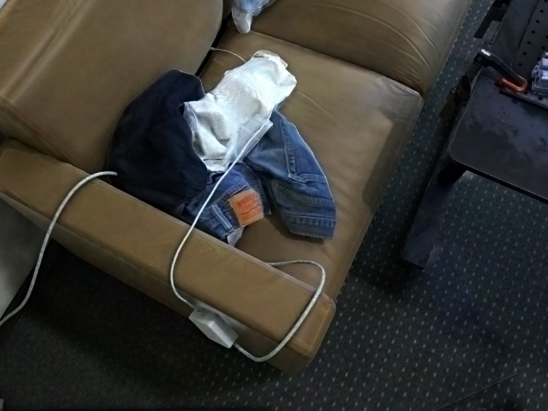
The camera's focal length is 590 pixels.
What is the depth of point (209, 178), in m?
1.174
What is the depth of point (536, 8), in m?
1.100
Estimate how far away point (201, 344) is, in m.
1.639
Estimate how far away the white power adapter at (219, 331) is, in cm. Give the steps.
True span ≈ 7.6 cm
Edges: (201, 314), (232, 344)
Apparent span = √((232 − 201)² + (344 − 314)²) = 43 px
Distance from the camera = focal length × true span ÷ apparent span = 590 × 7.6 ÷ 43 = 104.3 cm
